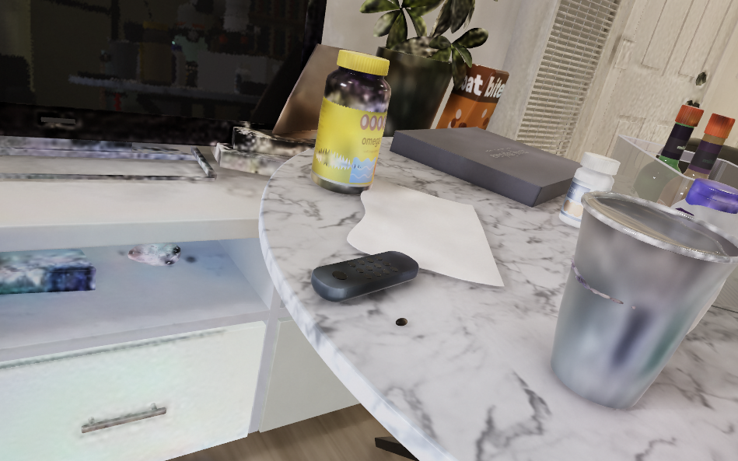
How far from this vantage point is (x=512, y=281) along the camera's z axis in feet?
1.62

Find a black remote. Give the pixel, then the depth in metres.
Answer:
[382,269], 0.425 metres

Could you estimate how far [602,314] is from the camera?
0.32 metres

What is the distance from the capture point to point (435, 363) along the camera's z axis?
347 mm

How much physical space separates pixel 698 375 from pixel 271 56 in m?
0.91

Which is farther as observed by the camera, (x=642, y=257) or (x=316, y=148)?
(x=316, y=148)

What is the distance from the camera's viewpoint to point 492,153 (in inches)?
34.18

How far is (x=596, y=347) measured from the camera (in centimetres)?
32.7

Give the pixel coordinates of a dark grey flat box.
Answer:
(484,149)

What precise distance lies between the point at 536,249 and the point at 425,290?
207 mm

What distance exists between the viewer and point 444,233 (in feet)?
1.85

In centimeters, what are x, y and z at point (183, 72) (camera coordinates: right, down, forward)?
(-34.6, -29.6, 95.5)

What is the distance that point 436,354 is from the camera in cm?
35.7

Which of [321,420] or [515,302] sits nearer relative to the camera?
[515,302]

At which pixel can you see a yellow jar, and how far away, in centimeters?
(361, 119), 57.8 centimeters

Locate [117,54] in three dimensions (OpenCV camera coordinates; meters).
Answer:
(-0.436, -0.306, 0.885)

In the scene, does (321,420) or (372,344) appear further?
(321,420)

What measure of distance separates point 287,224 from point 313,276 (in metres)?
0.13

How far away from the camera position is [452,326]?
39.5 cm

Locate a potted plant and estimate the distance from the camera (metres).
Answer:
(414,74), 1.096 metres

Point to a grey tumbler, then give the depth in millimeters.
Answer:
[655,275], 294 millimeters

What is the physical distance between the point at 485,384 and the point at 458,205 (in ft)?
1.16

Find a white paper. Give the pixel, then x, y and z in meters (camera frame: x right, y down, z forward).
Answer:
[441,247], at (0.074, 0.018, 0.526)
